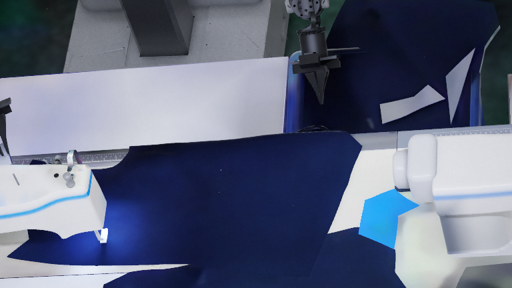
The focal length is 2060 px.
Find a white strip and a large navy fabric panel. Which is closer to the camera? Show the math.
White strip: at (389, 111), depth ≈ 455.4 cm
Large navy fabric panel: at (221, 199), depth ≈ 413.7 cm
Comparison: 413.7 < 455.4
Closer to the camera: large navy fabric panel
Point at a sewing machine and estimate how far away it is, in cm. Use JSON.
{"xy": [77, 206], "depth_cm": 398.0}
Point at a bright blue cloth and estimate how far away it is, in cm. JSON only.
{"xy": [377, 228], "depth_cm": 402.3}
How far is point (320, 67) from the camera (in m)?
4.460
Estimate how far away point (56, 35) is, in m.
5.440
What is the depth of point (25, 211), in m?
3.955
